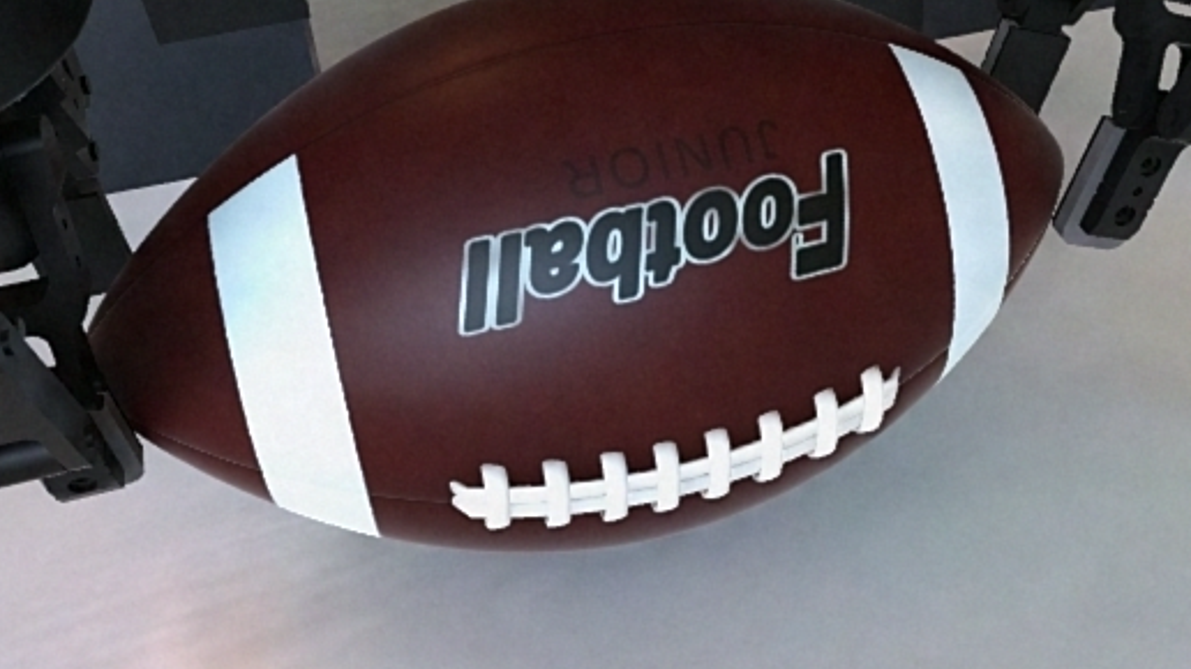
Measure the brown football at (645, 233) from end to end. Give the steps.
True size ≈ 21.5 cm
Opposite edges: (185, 463), (978, 67)
Size in pixels = √((978 − 185)² + (463 − 67)²) = 886 px
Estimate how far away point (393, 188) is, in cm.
31.1
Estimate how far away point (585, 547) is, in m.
0.350
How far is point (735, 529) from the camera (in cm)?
39.7
